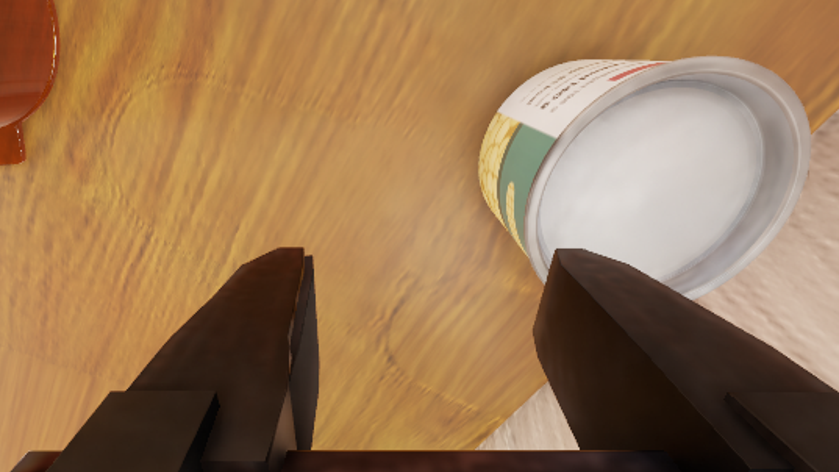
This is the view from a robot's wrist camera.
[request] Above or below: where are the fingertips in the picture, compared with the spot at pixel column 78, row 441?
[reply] Above.
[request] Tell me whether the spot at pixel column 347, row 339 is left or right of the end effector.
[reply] Left.
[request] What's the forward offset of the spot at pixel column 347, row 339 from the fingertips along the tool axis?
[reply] About 8.5 centimetres.
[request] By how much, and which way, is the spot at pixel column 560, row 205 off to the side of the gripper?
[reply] 3.9 centimetres right.
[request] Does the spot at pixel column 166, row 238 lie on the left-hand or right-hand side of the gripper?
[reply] Left.
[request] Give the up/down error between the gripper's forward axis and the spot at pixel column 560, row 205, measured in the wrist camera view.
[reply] 0.9 centimetres up.
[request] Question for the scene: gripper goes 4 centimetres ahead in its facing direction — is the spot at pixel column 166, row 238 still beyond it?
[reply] Yep.
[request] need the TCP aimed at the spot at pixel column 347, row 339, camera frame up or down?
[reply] Down.
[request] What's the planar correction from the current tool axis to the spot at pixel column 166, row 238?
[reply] 9.7 centimetres left; 2.3 centimetres down.
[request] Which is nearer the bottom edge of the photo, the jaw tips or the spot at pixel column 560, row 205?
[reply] The jaw tips.
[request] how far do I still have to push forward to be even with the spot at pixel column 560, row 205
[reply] About 3.4 centimetres.
